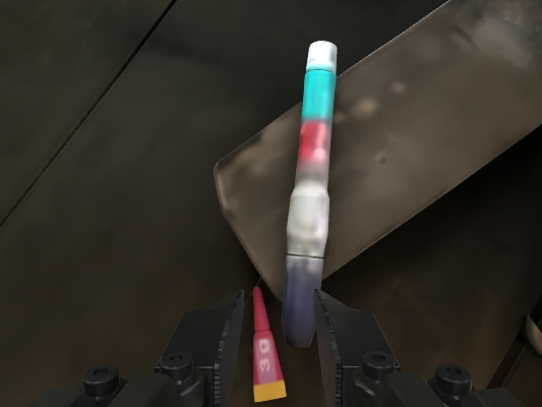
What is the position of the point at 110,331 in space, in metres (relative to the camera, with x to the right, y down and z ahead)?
(-0.096, 0.076, 0.257)

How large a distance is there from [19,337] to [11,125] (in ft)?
0.433

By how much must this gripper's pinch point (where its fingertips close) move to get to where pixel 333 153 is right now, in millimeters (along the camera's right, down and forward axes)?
(26, -56, 46)

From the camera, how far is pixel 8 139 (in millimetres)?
274

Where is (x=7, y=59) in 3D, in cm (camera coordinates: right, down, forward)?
(-17.1, -9.4, 28.1)

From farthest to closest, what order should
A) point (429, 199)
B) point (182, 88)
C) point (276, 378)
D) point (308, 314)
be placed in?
1. point (182, 88)
2. point (276, 378)
3. point (429, 199)
4. point (308, 314)

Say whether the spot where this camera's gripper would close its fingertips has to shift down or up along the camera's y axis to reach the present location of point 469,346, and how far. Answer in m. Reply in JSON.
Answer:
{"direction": "down", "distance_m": 0.052}

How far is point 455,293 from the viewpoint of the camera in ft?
0.830

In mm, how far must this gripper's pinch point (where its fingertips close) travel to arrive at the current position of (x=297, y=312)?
27

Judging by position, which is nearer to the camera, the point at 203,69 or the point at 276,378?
the point at 276,378

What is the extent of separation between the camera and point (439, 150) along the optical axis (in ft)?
0.632

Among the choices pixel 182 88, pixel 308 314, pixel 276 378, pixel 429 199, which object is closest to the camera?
pixel 308 314

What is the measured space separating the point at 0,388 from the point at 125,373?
75mm

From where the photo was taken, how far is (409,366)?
24.9 centimetres

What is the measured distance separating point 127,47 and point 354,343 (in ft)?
0.829

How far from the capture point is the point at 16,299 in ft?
0.858

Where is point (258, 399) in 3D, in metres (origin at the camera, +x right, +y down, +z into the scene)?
(-0.007, 0.114, 0.247)

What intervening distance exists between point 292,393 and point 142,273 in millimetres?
114

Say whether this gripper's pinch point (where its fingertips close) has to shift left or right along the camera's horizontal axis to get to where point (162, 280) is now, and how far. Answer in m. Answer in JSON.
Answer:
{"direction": "left", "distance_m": 0.069}

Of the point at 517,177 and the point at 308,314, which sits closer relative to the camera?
the point at 308,314

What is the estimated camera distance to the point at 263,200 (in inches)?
7.61

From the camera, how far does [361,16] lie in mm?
276

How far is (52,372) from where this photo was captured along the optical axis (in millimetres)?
255

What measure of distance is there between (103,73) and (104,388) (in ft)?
0.809

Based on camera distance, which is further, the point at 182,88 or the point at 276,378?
the point at 182,88

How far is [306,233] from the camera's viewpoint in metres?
0.174

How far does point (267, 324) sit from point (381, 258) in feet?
0.258
